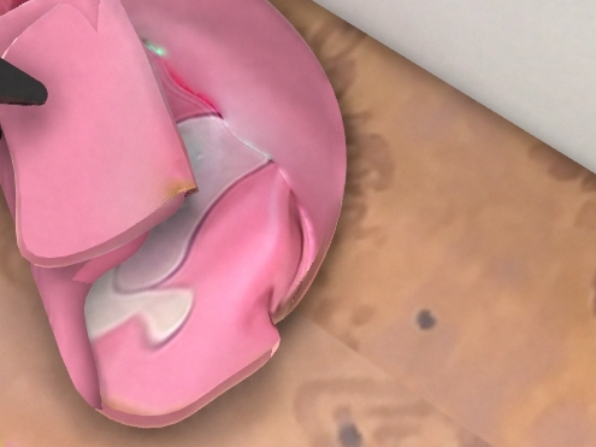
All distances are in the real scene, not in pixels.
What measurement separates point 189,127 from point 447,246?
0.360ft

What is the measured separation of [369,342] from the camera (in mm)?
857

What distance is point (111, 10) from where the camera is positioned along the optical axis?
82.1 cm

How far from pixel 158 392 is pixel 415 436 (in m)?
0.10

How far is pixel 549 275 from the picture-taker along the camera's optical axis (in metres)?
0.87

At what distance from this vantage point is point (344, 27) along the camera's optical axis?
901mm

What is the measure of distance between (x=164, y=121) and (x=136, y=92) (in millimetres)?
14

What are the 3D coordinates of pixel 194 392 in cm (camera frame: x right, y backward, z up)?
(-3.6, -81.0, -5.9)

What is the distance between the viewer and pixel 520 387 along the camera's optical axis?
857mm

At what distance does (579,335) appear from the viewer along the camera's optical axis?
34.13 inches

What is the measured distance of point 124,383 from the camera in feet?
2.66

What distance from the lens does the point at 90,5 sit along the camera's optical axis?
0.82m

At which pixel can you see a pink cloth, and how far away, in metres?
(213, 87), 0.855 metres

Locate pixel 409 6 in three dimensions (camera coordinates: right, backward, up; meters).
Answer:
(0.042, -0.860, 0.081)

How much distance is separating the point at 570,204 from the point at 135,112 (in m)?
0.18
